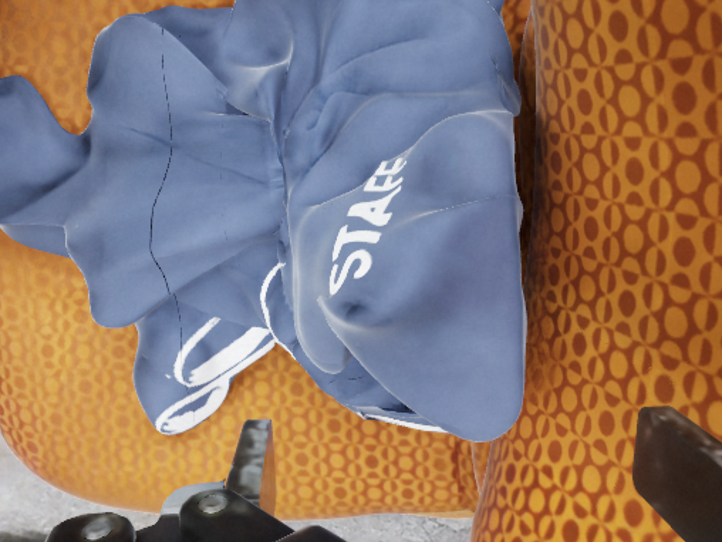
the surface at x=346, y=36 or the blue hooded sweatshirt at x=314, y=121 nearest fingertips	blue hooded sweatshirt
the surface at x=208, y=259 or the surface at x=627, y=366 nearest fingertips	surface at x=627, y=366
